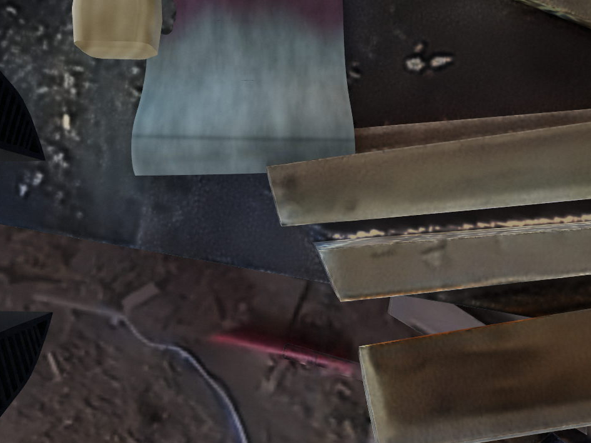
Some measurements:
<question>What distance separates the long brown plank seen at x=471, y=374 from the camera?</question>
<answer>Relative to the camera, the long brown plank seen at x=471, y=374 sits at a depth of 11.8 inches.</answer>
<question>Looking at this photo, what's the depth of the spot at x=423, y=385?</question>
<answer>The spot at x=423, y=385 lies at roughly 11.7 inches from the camera.</answer>
<question>Between the spot at x=214, y=162 and the long brown plank seen at x=471, y=374, how far is it?</question>
<answer>Going straight from the long brown plank seen at x=471, y=374 to the spot at x=214, y=162 covers 5.7 inches.</answer>
<question>What's the straight distance from the spot at x=585, y=425 over to the spot at x=439, y=258?</question>
<answer>Taking depth into account, the spot at x=585, y=425 and the spot at x=439, y=258 are 3.8 inches apart.</answer>
